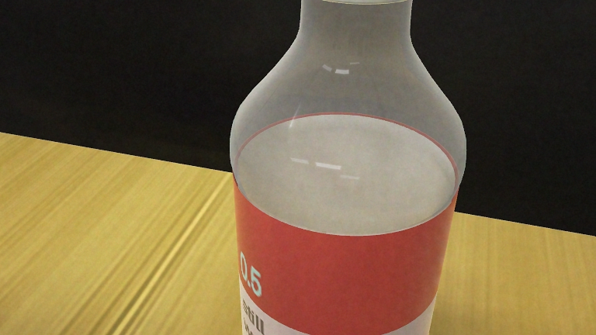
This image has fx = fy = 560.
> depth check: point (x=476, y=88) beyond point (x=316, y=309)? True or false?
true
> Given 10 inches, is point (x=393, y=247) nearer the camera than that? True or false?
true
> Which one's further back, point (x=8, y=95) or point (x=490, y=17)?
My answer is point (x=8, y=95).
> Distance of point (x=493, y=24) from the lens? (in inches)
14.4 inches, roughly.
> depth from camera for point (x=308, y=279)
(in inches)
Looks like 5.4 inches.
